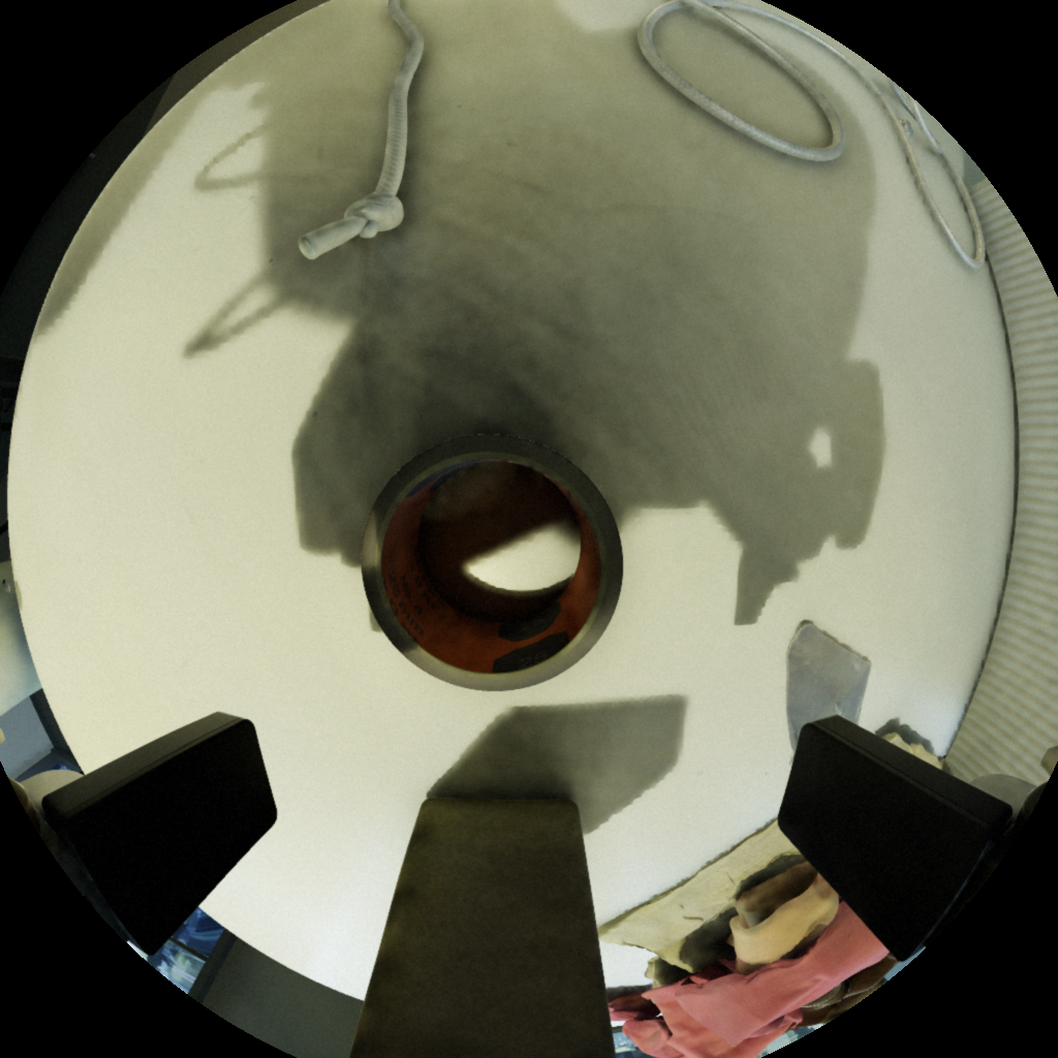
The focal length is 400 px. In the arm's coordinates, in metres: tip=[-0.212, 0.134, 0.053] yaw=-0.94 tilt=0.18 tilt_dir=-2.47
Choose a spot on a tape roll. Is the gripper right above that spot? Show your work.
Tape roll: pixel (579, 608)
Where the gripper would land: (525, 666)
Offset right in the picture ≈ 0.010 m
Offset up in the picture ≈ 0.022 m
Picture right, in the arm's axes = (cos(yaw), sin(yaw)) = (cos(-0.94), sin(-0.94)) = (0.590, -0.808)
Picture up, in the arm's axes = (-sin(yaw), cos(yaw)) = (0.808, 0.590)
Move = offset right × picture right + offset up × picture up = 0.010 × (0.590, -0.808) + 0.022 × (0.808, 0.590) = (0.024, 0.005) m
Goal = tip + move = (-0.212, 0.134) + (0.024, 0.005) = (-0.188, 0.139) m
Distance to move = √(0.024² + 0.005²) = 0.025 m
Lined up (within 0.02 m)? 0.025 ≥ 0.02, so no
